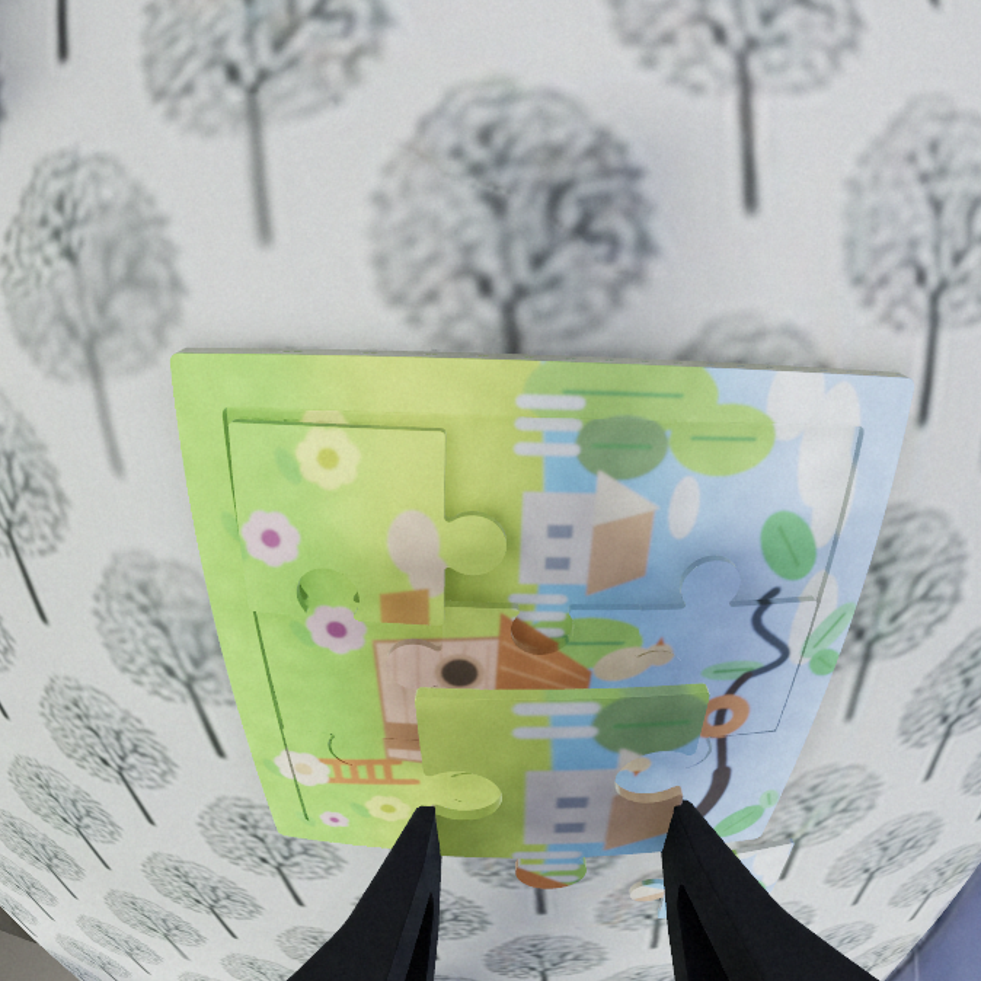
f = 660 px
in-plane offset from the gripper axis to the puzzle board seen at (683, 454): 0.026m right, 0.052m up
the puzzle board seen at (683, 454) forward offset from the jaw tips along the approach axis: 0.044m
